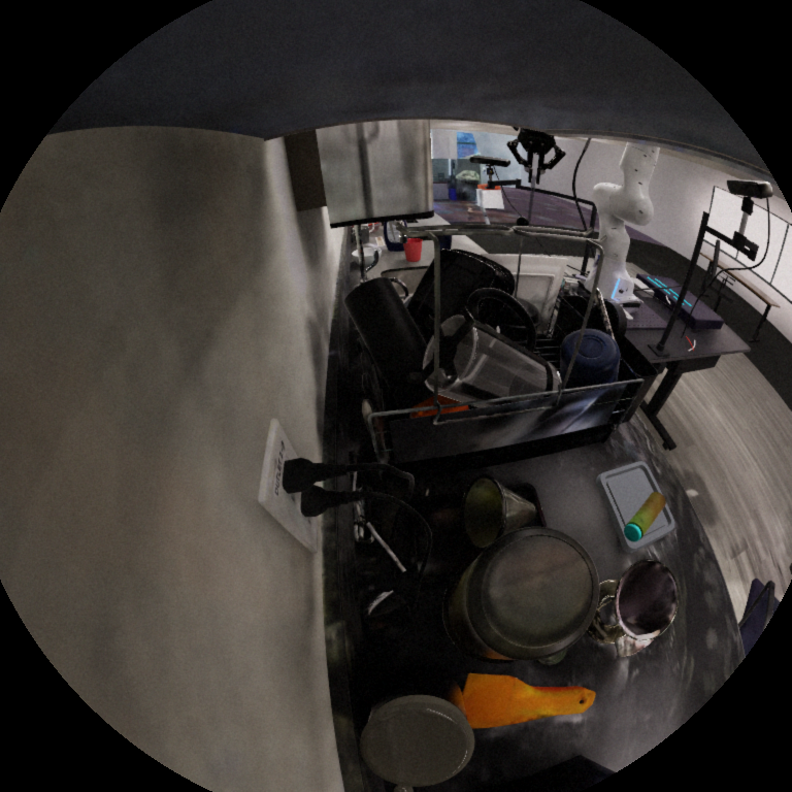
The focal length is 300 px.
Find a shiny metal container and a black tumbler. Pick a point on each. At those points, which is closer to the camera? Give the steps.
Shiny metal container: at (641, 582), depth ≈ 23.8 cm
Black tumbler: at (393, 351), depth ≈ 38.1 cm
Comparison: 23.8 < 38.1
Answer: shiny metal container
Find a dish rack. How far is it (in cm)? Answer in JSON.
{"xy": [493, 429], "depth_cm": 36.7}
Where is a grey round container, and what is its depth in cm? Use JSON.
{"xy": [411, 730], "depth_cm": 11.0}
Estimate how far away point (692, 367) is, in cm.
85.1
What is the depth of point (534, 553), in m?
0.172
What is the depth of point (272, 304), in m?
0.248
